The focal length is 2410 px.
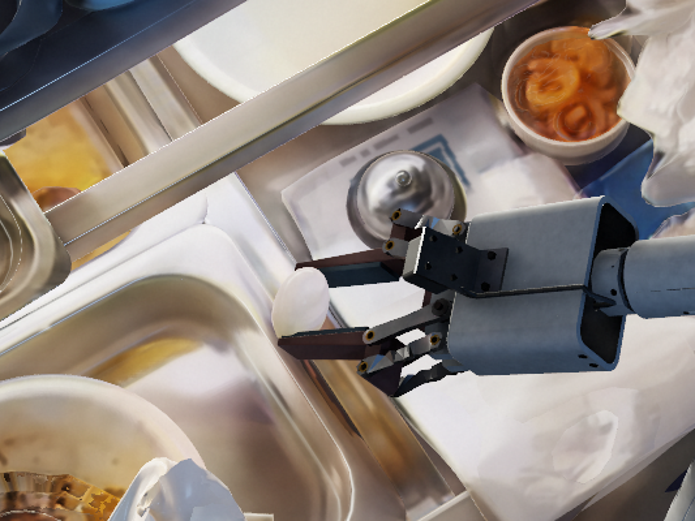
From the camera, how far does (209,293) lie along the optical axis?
5.487 feet

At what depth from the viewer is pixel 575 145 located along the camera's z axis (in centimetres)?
170.8

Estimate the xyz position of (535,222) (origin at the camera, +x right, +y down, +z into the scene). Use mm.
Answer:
(97, -20, 1247)

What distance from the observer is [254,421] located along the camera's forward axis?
1673 millimetres

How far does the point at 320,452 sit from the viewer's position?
165.5 centimetres

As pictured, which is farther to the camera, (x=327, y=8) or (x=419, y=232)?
(x=327, y=8)

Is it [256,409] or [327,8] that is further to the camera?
[327,8]

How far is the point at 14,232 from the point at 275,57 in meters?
0.467

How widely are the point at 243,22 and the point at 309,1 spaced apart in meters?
0.053

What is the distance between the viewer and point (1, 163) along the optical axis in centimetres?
137.2

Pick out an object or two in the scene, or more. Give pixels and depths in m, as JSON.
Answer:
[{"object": "egg", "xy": [294, 310], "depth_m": 1.322}]

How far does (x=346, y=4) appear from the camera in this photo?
1.808m

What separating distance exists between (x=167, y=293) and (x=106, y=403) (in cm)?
10.5

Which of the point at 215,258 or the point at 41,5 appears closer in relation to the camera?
the point at 41,5

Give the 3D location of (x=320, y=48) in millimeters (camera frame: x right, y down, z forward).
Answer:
(-20, -158, 1792)

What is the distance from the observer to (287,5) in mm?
1806

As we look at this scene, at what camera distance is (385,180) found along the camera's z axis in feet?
5.546

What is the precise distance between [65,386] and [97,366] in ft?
0.277
